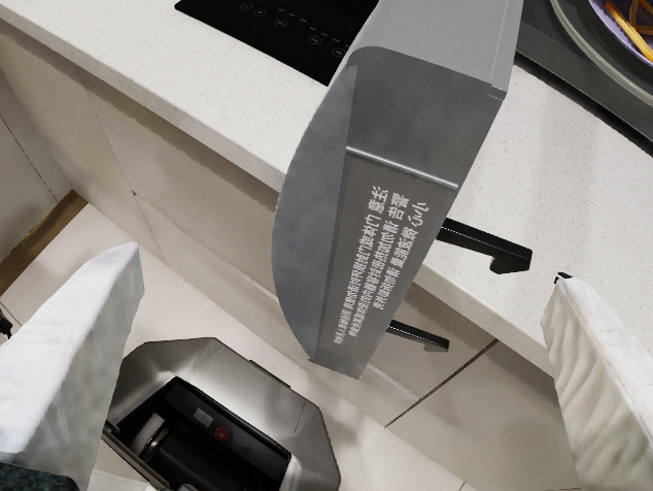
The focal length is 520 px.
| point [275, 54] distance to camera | 0.49m |
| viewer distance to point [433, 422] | 0.79m |
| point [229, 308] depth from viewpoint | 1.08m |
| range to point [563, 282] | 0.11m |
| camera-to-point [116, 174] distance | 0.86m |
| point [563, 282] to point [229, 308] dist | 1.01m |
